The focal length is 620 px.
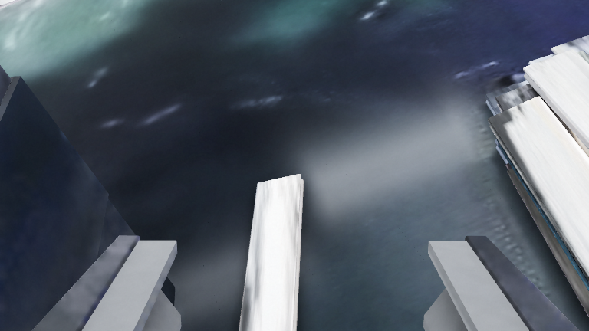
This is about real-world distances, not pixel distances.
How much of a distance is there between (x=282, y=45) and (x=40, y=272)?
0.312 meters

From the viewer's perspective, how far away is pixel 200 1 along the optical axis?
0.599 meters

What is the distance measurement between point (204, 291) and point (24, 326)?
0.443 feet

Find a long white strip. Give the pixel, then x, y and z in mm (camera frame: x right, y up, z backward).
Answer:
[535,139], at (110, 12, -283)

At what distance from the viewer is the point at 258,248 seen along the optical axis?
322 millimetres

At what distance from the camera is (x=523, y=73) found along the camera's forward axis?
0.366 metres

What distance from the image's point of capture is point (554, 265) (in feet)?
0.877

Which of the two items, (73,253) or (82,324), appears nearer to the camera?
(82,324)

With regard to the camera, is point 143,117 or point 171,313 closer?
point 171,313

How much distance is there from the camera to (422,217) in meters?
0.311

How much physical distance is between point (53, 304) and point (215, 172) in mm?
189

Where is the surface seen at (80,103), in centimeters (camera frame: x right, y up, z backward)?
(-18.2, 5.3, -52.7)

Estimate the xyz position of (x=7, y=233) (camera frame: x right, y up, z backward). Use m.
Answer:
(-0.093, -0.022, -0.202)

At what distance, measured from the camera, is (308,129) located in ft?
1.295

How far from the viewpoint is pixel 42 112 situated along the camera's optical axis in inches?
9.83

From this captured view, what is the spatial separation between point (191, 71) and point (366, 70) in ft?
0.512

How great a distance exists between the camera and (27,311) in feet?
0.652

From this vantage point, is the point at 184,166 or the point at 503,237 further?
the point at 184,166
